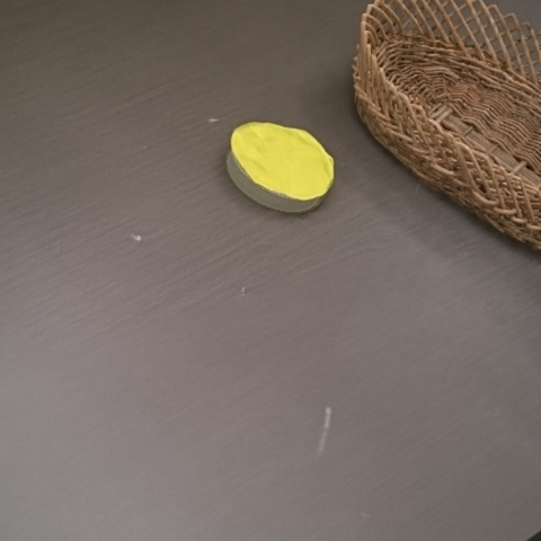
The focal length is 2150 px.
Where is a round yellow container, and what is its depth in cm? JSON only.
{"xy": [293, 157], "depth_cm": 176.2}
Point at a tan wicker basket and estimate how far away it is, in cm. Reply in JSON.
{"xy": [448, 158], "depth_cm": 179.2}
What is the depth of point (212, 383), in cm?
156.1
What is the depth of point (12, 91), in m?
1.722
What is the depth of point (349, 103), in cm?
188.1
